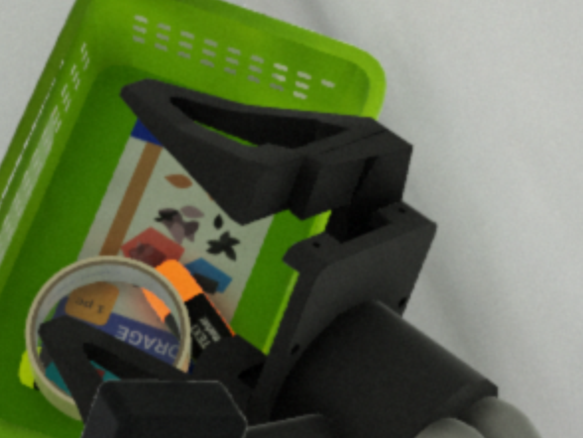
The point at (225,298) closer than 500 cm to the lens?
Answer: yes
The point at (310,270) closer than 80 cm to the lens?
Answer: no
The point at (250,74) closer than 100 cm to the lens?
Answer: no
